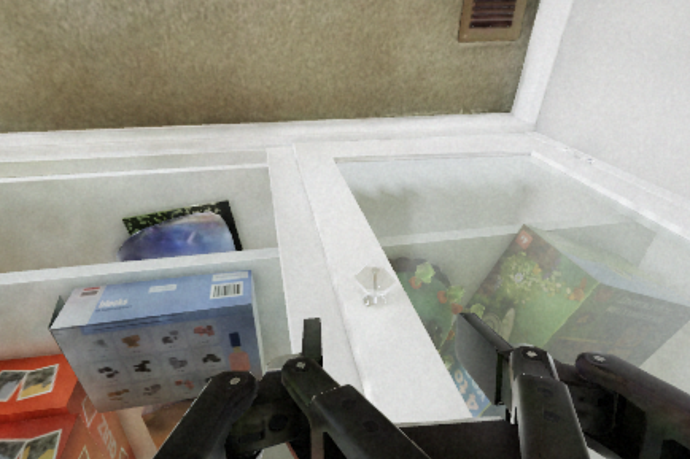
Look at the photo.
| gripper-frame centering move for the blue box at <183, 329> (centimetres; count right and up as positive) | (-16.9, -9.4) |
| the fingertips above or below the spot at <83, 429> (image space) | above |
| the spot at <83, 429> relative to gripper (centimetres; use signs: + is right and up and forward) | (-28.7, -21.0, 22.3) |
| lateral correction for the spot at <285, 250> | left |
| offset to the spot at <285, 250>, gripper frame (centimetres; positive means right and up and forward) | (-6.3, -1.4, 23.6) |
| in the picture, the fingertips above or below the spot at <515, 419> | above |
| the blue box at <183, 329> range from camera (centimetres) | 39.0 |
